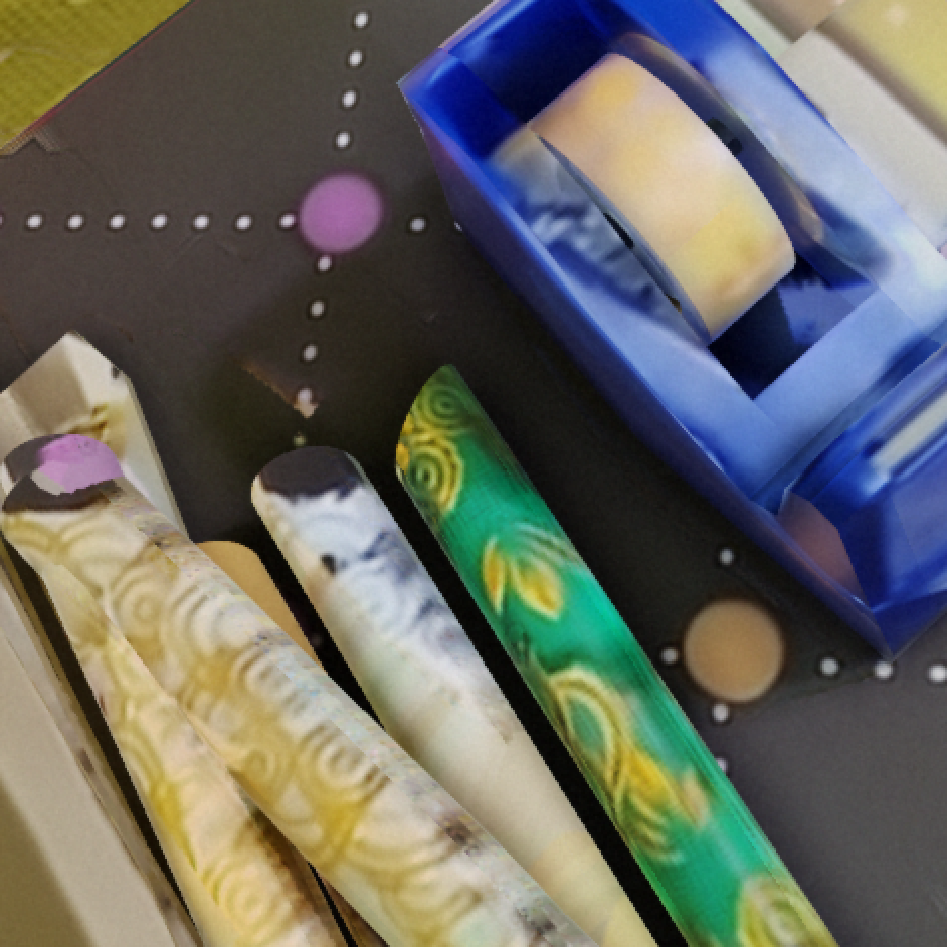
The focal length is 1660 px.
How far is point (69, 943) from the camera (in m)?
0.210
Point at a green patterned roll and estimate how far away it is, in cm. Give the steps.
Location: (789, 939)
Opposite edges: (577, 767), (676, 701)
Span in the image = √((676 − 577)² + (767 − 701)²) = 119 px
Real span ≈ 1.6 cm
Depth = focal length × real span / span in the image = 1660 × 1.6 / 119 = 22.3 cm
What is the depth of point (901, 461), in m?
0.192
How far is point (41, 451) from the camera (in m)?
0.233
